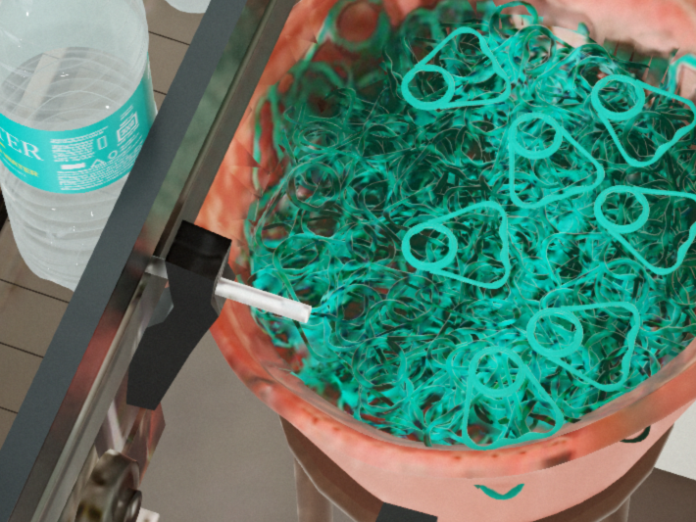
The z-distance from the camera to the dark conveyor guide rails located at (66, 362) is 1.35 m.
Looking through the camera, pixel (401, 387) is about 1.55 m away.
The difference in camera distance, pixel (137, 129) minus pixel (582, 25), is -0.23 m.
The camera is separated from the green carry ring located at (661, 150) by 1.55 m.
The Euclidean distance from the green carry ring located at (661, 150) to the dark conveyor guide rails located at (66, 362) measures 0.41 m.
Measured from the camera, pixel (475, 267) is 1.57 m away.
